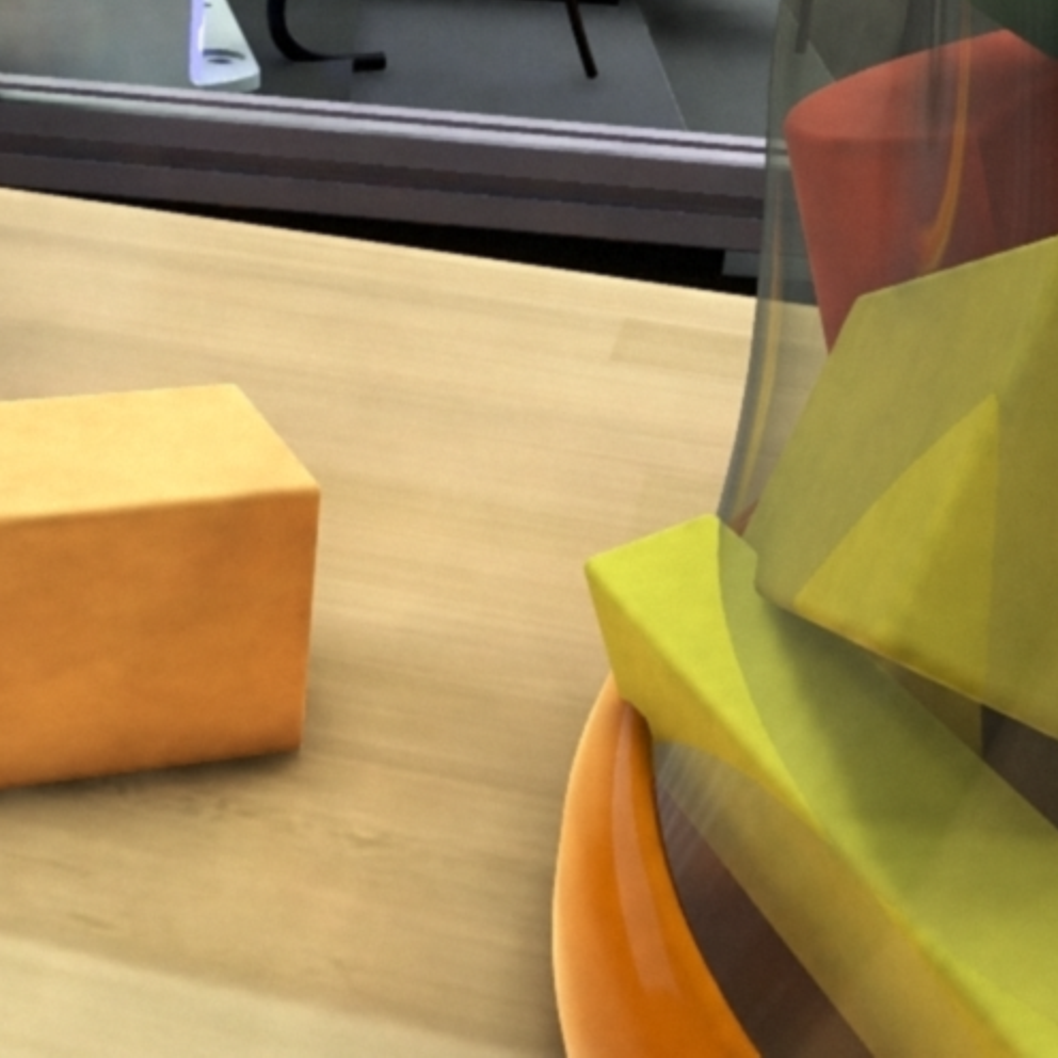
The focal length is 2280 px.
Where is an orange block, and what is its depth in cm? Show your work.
Pixel: (135, 619)
Edge pixels: (1, 401), (31, 784)
Size in the image = sqrt((31 - 1)**2 + (784 - 401)**2) = 384 px
Real size ~ 5.2 cm
Depth = focal length * real size / size in the image = 2280 * 5.2 / 384 = 30.9 cm
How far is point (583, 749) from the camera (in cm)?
27.5
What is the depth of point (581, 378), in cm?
44.1
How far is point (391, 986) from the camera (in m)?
0.263
